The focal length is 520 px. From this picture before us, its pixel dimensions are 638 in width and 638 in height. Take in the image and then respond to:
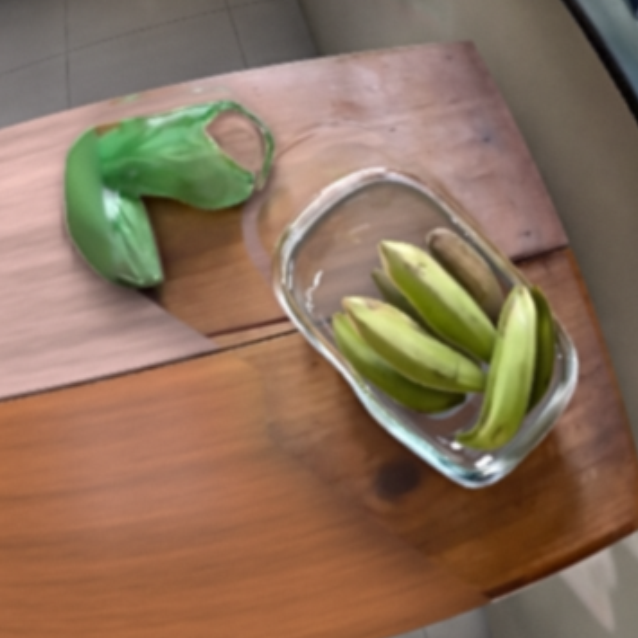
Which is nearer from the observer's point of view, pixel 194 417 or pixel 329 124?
pixel 194 417

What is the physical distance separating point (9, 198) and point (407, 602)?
0.555m

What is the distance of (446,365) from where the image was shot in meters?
0.382

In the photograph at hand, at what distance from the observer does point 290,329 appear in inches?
18.20

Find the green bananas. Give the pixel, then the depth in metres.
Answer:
[410, 367], 0.382 metres

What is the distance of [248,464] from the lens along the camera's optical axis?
17.13 inches

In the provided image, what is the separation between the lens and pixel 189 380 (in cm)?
44.7

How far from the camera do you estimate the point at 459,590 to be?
41.9 cm

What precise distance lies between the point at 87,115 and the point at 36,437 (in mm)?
342

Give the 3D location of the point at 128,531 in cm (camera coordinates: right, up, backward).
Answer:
(-16.4, -19.3, -41.6)

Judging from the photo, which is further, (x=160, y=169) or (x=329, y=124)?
(x=329, y=124)

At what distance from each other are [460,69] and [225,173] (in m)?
0.301

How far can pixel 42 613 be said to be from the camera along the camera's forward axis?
39.1cm

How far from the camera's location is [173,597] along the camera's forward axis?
1.330 feet

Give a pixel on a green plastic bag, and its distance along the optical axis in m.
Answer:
[128,254], 0.437 m

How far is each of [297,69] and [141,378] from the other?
14.29 inches

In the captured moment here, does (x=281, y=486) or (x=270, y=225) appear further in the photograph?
(x=270, y=225)

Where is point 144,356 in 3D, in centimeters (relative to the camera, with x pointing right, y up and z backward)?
(-15.5, -3.7, -44.9)

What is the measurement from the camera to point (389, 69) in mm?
527
